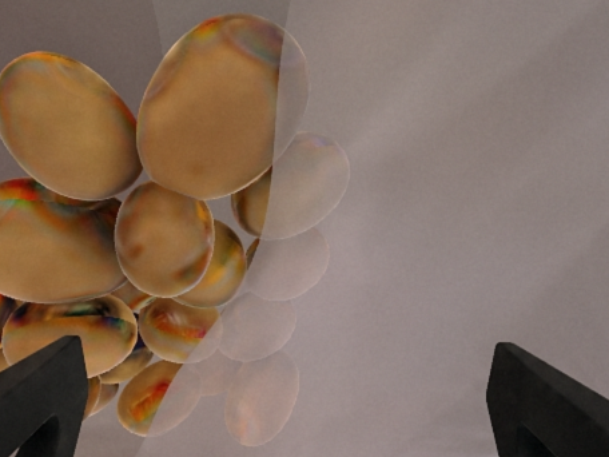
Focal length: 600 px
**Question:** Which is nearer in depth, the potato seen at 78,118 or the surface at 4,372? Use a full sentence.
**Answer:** Of the potato seen at 78,118 and the surface at 4,372, nearest the camera position is the surface at 4,372.

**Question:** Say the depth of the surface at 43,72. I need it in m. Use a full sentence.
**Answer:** The camera sees the surface at 43,72 at a depth of 0.197 meters.

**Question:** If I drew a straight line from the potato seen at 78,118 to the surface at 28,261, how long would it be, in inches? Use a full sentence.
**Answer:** The potato seen at 78,118 and the surface at 28,261 sit about 2.6 inches from each other.

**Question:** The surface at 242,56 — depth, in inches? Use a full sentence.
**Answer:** In camera coordinates, the surface at 242,56 has a depth of 7.4 inches.

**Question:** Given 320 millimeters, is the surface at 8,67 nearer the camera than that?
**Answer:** Yes.

